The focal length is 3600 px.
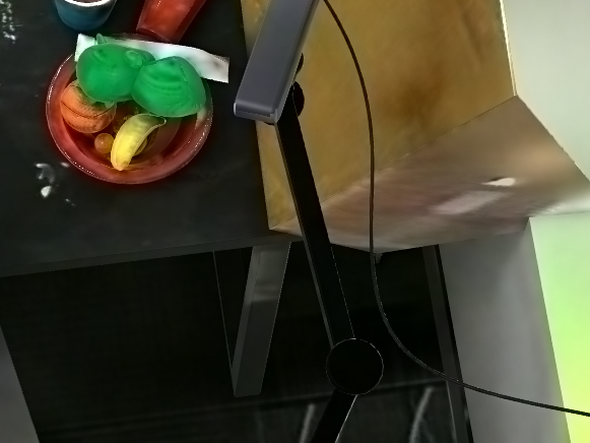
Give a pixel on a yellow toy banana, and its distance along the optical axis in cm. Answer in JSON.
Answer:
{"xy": [120, 151], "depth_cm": 395.8}

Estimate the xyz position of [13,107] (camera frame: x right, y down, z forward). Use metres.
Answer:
(-0.316, -0.128, 4.047)

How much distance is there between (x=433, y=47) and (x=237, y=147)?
1.117ft

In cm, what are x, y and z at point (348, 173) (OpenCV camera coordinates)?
(5.8, -5.2, 388.2)

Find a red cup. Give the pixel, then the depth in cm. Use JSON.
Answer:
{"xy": [167, 6], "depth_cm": 402.8}

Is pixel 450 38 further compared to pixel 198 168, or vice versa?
pixel 198 168

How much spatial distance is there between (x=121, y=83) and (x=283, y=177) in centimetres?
20.8

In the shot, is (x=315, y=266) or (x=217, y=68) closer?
(x=315, y=266)

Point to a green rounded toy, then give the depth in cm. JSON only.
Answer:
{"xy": [109, 61], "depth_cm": 392.0}

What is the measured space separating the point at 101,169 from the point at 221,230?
0.506 ft

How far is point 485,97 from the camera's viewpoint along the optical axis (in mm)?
3730

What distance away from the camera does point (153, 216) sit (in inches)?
158.20

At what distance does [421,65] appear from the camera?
150.13 inches

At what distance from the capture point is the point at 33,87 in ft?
13.306

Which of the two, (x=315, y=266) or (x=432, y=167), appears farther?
(x=432, y=167)

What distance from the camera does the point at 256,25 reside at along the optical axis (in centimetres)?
403.8

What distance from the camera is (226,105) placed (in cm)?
406.6

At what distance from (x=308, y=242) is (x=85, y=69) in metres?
0.498

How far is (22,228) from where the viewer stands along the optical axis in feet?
13.134

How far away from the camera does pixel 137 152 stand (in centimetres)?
401.8
